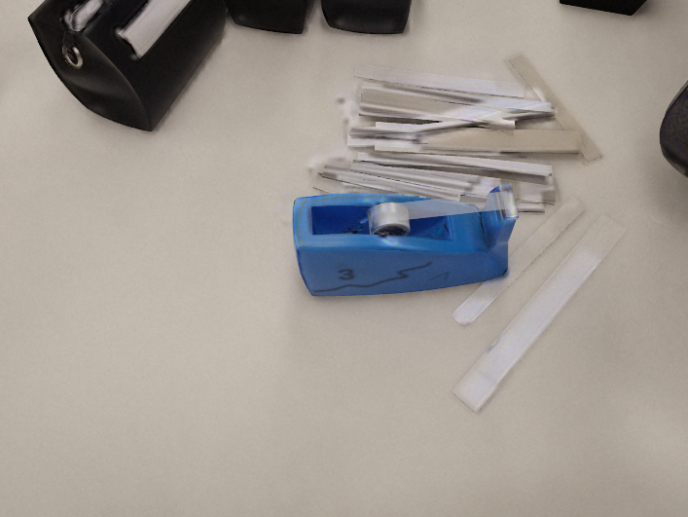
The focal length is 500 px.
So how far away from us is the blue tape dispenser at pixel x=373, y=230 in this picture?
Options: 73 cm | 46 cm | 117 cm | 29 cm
46 cm
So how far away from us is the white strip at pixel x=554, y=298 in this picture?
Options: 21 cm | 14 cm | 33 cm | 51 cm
51 cm
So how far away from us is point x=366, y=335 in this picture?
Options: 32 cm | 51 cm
51 cm
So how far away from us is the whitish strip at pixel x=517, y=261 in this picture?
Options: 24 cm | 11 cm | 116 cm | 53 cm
53 cm
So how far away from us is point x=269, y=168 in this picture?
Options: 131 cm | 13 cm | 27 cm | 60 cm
60 cm
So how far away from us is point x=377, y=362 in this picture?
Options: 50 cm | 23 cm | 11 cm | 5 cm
50 cm
